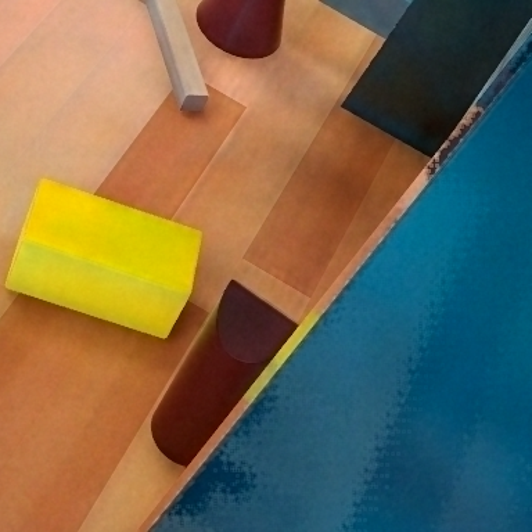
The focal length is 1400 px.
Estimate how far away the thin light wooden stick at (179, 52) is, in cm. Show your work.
Actual size ≈ 1.3 cm
Edge pixels: (163, 58), (192, 49)
Size in pixels = √((192 - 163)² + (58 - 49)²) = 30 px
Depth = focal length · actual size / size in pixels = 1400 · 1.3 / 30 = 60.7 cm
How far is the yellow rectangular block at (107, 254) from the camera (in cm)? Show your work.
Actual size ≈ 3.9 cm
Edge pixels: (88, 314), (124, 206)
Size in pixels = √((124 - 88)² + (314 - 206)²) = 114 px
Depth = focal length · actual size / size in pixels = 1400 · 3.9 / 114 = 47.9 cm
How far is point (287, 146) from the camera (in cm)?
56.9
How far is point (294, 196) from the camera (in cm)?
55.3
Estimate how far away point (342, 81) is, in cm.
60.5
